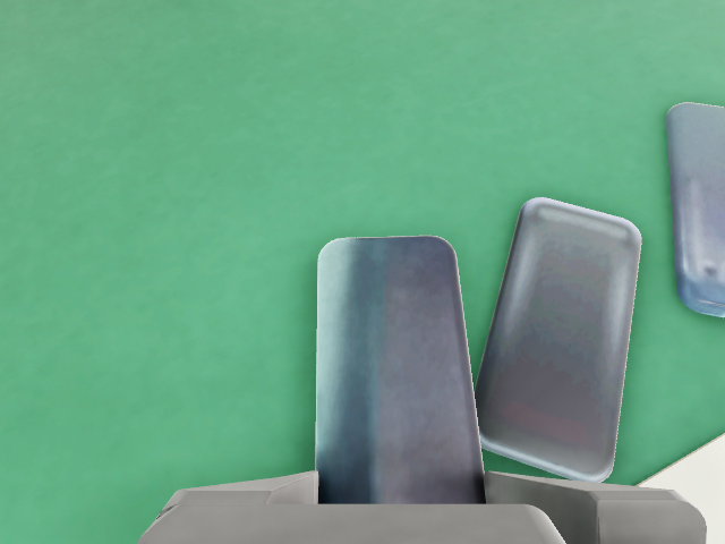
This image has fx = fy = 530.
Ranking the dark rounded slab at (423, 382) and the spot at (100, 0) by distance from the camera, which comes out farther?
the spot at (100, 0)
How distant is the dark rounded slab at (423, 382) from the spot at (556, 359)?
6.3 cm
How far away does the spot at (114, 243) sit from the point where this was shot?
24.6 cm
